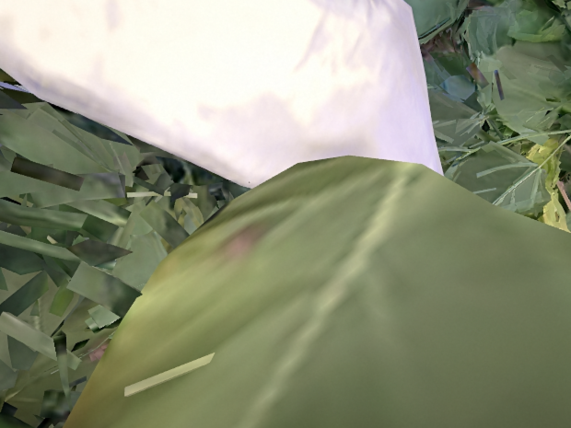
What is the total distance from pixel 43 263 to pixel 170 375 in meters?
0.128

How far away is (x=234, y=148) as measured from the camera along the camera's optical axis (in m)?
0.193

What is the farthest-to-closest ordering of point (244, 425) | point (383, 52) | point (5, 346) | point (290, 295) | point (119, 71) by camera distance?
point (383, 52) > point (5, 346) > point (119, 71) > point (290, 295) > point (244, 425)

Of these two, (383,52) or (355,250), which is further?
(383,52)

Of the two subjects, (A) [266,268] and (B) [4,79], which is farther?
(B) [4,79]

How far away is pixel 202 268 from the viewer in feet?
0.370

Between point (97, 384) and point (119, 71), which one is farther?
point (119, 71)

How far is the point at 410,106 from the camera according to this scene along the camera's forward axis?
0.828 ft

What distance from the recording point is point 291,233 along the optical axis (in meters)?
0.106

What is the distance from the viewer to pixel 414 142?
0.839ft

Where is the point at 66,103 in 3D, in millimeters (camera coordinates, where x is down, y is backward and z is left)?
(-43, -148, 85)

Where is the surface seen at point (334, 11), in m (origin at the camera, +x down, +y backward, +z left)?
(-0.112, -0.213, -0.027)

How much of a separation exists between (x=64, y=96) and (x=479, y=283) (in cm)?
15.5

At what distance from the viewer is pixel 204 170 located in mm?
191

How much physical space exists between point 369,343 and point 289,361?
0.053 feet

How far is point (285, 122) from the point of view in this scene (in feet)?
0.675

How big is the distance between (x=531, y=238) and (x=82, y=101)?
157 mm

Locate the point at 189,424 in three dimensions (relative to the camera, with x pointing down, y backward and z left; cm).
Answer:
(3.9, -7.1, 1.8)

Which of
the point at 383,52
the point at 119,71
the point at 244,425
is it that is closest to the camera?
the point at 244,425

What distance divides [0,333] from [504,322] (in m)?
0.216

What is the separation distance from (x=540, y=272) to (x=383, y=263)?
0.028m

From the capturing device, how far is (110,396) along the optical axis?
0.089 m

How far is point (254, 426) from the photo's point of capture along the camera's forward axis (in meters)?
0.063
